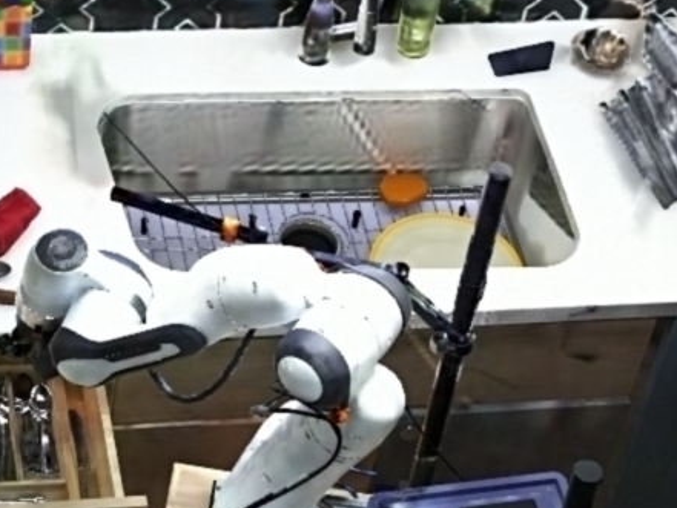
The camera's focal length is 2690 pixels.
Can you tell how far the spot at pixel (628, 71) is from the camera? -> 4.63 metres
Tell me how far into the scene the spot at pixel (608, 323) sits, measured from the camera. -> 4.30 metres
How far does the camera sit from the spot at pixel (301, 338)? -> 3.37 metres
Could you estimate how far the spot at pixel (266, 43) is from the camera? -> 4.54 metres
